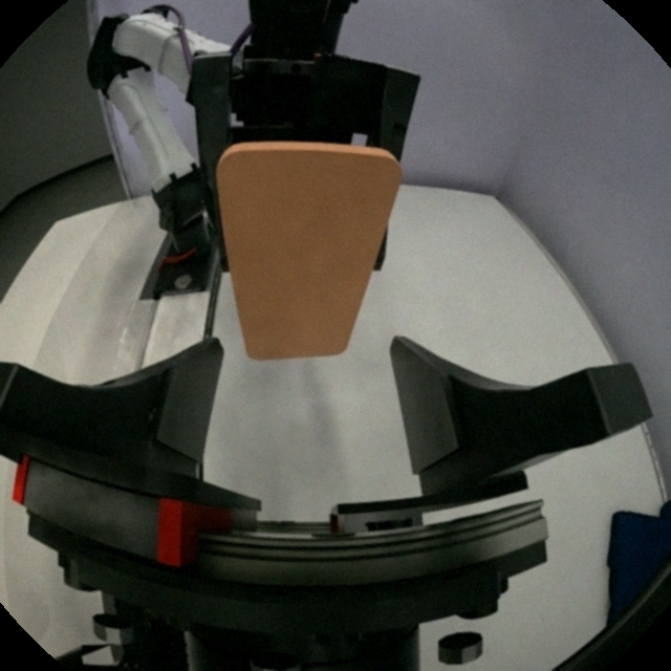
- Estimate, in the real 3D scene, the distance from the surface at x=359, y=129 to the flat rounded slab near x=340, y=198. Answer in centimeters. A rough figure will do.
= 8
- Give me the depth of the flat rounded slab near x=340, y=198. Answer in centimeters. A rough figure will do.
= 12
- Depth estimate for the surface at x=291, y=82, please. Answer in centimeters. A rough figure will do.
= 14
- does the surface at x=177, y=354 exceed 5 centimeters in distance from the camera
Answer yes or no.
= yes
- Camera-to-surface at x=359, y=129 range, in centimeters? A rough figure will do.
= 16
